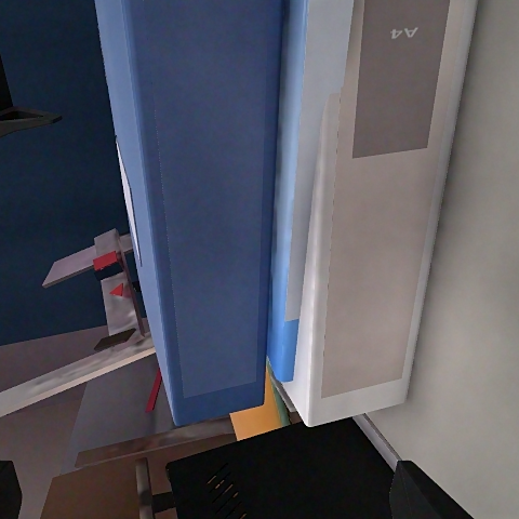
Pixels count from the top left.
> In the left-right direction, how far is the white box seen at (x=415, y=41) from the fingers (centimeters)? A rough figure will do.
8 to the right
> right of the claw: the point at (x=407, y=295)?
yes
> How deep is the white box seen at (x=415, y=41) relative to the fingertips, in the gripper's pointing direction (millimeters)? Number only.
115
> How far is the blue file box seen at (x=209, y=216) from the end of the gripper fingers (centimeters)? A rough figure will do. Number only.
12
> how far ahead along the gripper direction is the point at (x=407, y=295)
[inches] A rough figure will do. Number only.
5
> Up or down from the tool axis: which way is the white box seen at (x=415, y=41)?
up
